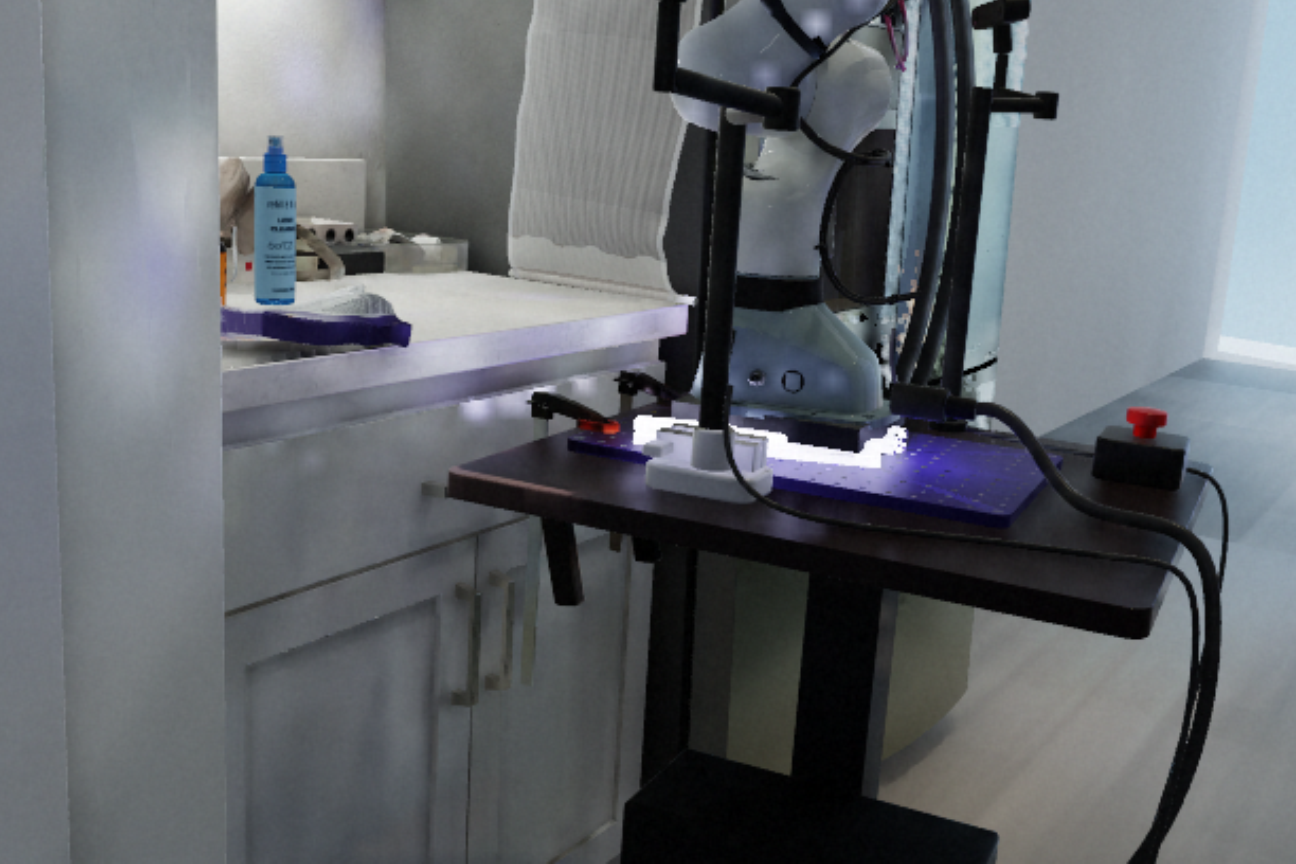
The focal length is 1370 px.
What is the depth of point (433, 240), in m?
2.060
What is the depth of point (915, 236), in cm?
221.4
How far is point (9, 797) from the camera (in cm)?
102.4
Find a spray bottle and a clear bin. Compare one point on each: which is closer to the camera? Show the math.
Spray bottle: at (267, 189), depth ~ 159.7 cm
Clear bin: at (450, 263), depth ~ 205.5 cm
Compare the depths: 159.7 < 205.5
Answer: spray bottle
